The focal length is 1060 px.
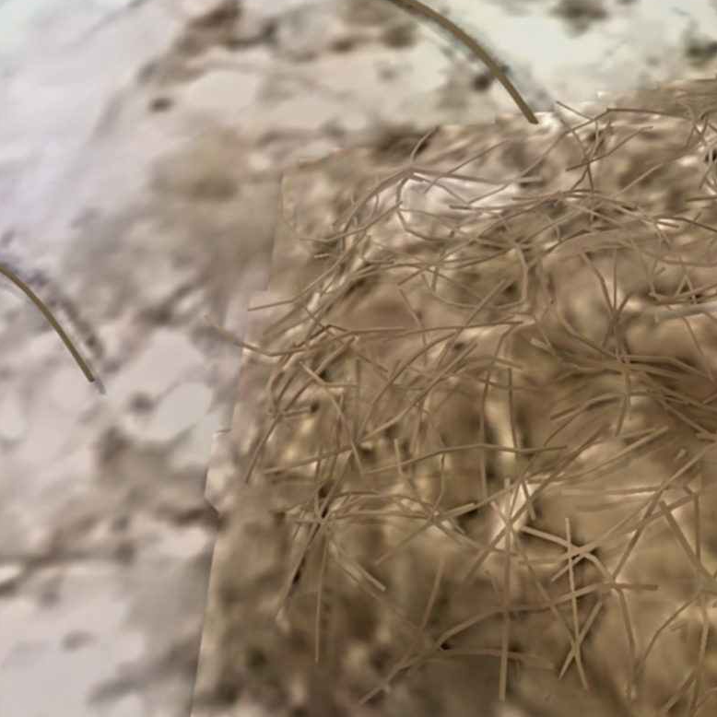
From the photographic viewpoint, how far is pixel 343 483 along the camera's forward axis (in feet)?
0.44

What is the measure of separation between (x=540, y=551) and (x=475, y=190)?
66 mm

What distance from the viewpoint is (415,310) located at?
14.4 centimetres

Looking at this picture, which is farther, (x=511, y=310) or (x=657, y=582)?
(x=511, y=310)

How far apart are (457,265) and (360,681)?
0.06m

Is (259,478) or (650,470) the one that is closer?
(650,470)

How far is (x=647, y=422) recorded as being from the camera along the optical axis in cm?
11.8

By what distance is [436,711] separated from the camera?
0.12 metres

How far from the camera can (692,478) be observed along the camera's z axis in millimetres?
107

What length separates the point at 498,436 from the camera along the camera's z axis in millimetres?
124

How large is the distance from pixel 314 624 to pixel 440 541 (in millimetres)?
18

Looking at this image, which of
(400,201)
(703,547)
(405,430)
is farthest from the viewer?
(400,201)

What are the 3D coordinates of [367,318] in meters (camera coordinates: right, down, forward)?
(0.001, -0.005, 0.143)

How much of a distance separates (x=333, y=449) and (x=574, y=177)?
0.06 metres

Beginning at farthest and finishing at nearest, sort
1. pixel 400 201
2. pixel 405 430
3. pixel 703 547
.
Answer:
pixel 400 201 > pixel 405 430 > pixel 703 547

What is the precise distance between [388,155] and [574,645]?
0.09 metres

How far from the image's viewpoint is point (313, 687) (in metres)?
0.13

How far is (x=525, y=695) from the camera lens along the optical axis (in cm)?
11.8

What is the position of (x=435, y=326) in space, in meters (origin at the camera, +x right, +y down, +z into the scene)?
(0.010, -0.004, 0.141)

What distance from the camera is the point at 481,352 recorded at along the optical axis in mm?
132

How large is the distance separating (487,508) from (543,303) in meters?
0.03

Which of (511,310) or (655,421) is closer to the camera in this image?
(655,421)

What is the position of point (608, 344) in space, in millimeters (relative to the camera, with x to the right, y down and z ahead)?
(32, -2, 133)
